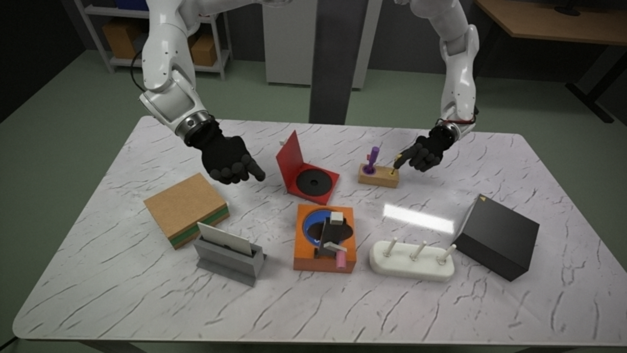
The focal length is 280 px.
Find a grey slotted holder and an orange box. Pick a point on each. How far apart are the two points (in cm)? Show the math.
Grey slotted holder: pixel (247, 265), depth ≈ 67.7 cm
Orange box: pixel (311, 258), depth ≈ 69.9 cm
Difference in the image plane ≈ 15.5 cm
Depth difference = 69.9 - 67.7 = 2.2 cm
Straight-line distance = √(difference in the image plane² + depth difference²) = √(15.5² + 2.2²) = 15.7 cm
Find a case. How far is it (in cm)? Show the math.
Pixel: (318, 190)
Opposite edges: (280, 150), (329, 199)
Size in the image = √((329 - 280)² + (199 - 150)²) = 69 px
Actual size ≈ 22.0 cm
Depth = focal length × actual size / size in the image = 280 × 22.0 / 69 = 89.3 cm
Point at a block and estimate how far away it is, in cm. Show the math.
Pixel: (380, 177)
Opposite edges: (358, 173), (399, 179)
Size in the image = √((399 - 358)² + (179 - 173)²) = 41 px
Actual size ≈ 13.4 cm
Depth = focal length × actual size / size in the image = 280 × 13.4 / 41 = 91.5 cm
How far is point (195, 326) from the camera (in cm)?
65.2
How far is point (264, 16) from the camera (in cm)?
219.5
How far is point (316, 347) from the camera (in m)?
1.27
